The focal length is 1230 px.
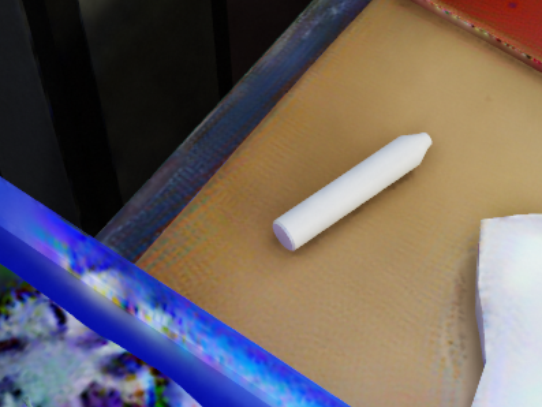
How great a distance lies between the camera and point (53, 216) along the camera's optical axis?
1.437 feet

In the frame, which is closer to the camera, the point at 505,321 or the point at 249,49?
the point at 505,321

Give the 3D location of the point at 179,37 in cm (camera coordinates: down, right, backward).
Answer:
(-10.0, -5.5, -74.8)

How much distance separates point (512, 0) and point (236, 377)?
263 millimetres

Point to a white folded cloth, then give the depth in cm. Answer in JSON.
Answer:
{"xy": [539, 387], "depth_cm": 45.7}

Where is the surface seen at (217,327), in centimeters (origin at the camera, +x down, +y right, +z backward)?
(4.1, -1.8, -41.3)

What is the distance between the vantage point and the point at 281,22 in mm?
1592

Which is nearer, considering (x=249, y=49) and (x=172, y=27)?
(x=172, y=27)

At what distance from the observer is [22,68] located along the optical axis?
680 millimetres

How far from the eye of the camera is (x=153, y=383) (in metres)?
0.403

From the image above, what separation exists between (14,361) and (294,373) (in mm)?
94

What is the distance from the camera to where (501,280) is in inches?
18.87

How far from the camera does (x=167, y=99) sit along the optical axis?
774 millimetres

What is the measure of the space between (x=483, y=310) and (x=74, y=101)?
301mm

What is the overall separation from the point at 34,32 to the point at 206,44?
160 millimetres

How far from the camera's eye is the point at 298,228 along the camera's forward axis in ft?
1.648

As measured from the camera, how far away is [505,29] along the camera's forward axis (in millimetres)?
568

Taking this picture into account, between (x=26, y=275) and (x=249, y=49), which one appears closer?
(x=26, y=275)

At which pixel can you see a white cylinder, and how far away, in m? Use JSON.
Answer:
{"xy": [299, 219], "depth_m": 0.503}
